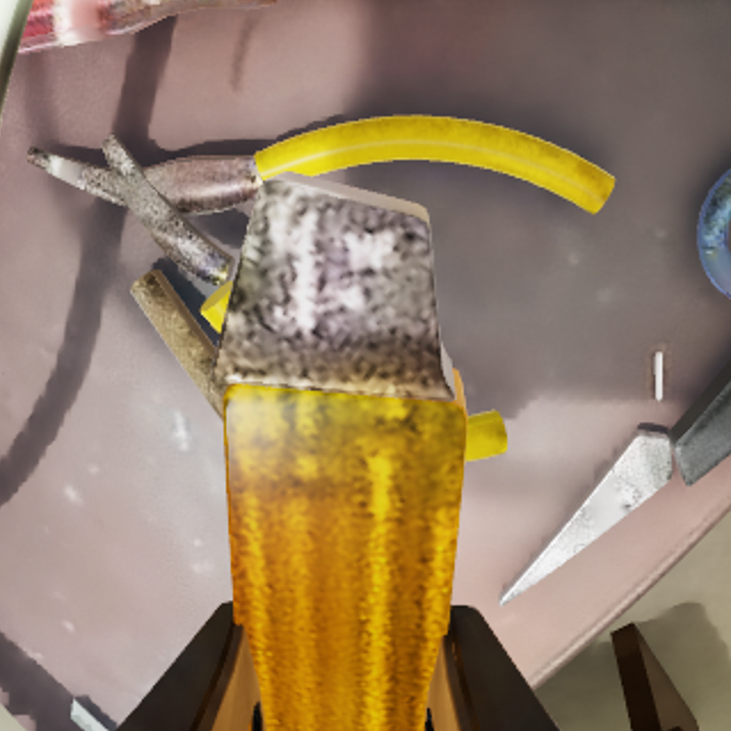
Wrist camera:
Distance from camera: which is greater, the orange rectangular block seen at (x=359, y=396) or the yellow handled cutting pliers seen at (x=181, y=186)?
The yellow handled cutting pliers.

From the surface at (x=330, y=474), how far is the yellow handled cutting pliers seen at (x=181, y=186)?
9.0 centimeters.

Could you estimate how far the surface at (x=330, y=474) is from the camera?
7.3 centimeters.

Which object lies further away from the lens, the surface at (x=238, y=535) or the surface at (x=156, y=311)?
The surface at (x=156, y=311).

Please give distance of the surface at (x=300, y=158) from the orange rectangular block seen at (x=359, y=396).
8.2 centimeters.

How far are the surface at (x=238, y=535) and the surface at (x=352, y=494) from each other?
1.3 centimeters.

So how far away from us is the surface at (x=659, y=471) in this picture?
15.6 centimeters.

